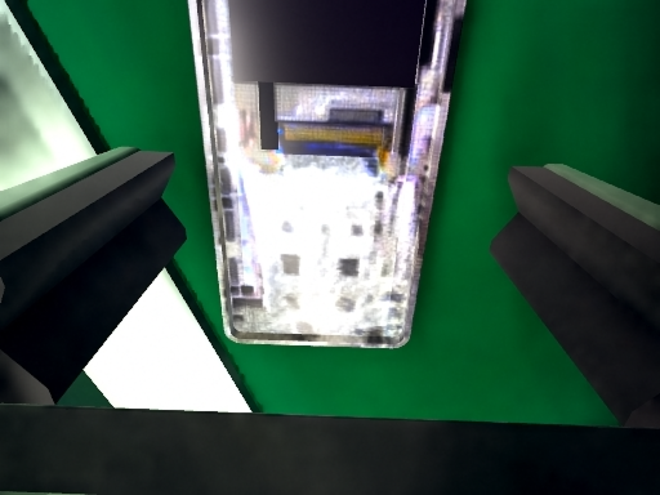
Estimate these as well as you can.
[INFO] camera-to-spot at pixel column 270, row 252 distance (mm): 108
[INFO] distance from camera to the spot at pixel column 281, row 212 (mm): 102
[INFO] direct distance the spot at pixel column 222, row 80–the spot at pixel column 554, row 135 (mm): 86
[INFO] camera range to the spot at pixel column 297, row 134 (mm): 93
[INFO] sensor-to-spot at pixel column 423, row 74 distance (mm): 87
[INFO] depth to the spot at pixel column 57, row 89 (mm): 92
